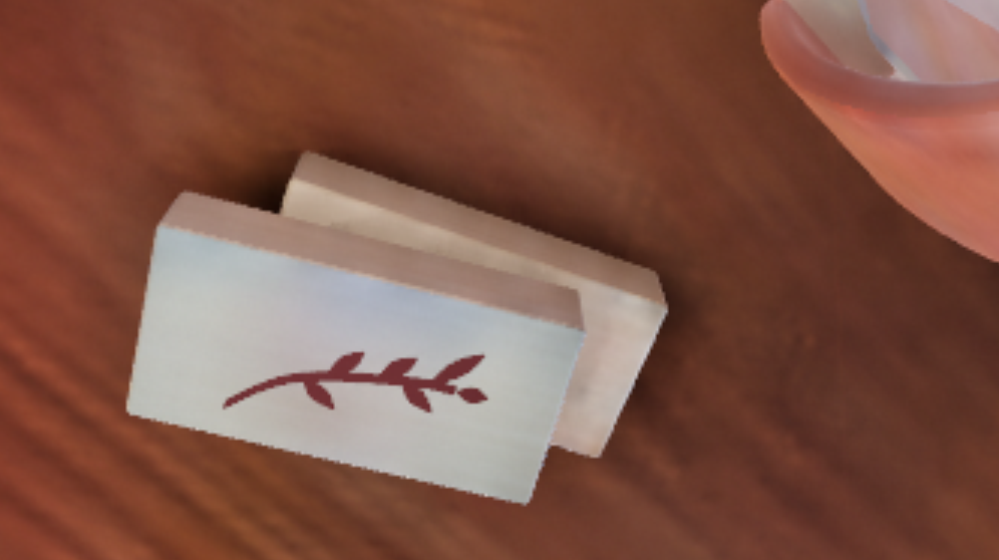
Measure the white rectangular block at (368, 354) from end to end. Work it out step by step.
Actual size ≈ 6.1 cm
Endpoints: (144, 299), (562, 403)
Size in pixels = √((562 - 144)² + (403 - 299)²) = 431 px
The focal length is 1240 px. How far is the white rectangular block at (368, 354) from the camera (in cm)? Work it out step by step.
Depth = focal length × actual size / size in pixels = 1240 × 6.1 / 431 = 17.5 cm
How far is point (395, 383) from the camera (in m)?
0.179
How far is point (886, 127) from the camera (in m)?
0.091
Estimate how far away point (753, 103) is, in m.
0.193
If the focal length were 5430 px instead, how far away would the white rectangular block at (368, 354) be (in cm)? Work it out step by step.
Depth = focal length × actual size / size in pixels = 5430 × 6.1 / 431 = 76.9 cm
